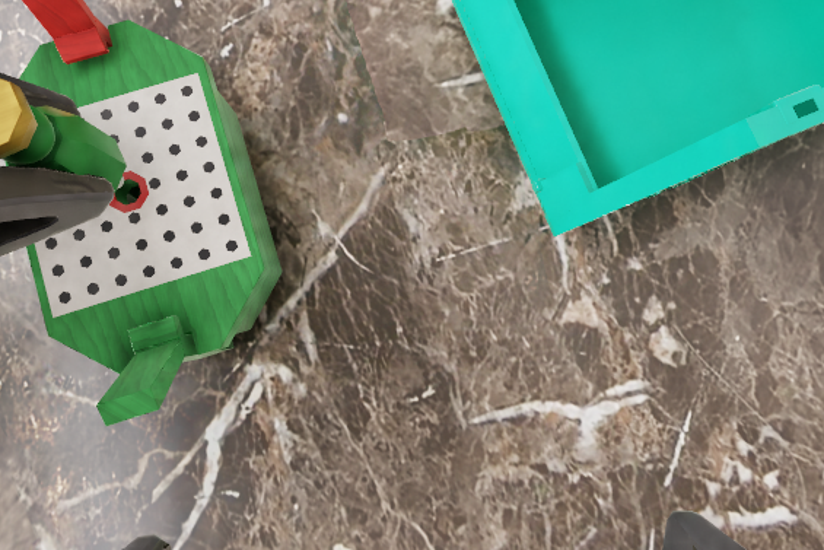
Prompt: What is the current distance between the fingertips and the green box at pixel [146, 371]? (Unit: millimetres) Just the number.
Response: 90

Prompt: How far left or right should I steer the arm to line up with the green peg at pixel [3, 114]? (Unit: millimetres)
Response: left 84

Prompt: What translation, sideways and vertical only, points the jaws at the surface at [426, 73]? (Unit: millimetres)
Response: right 9, then up 65

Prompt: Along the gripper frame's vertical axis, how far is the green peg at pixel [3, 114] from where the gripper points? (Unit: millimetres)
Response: up 67

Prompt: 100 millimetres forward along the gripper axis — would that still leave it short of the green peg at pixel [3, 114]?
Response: No.

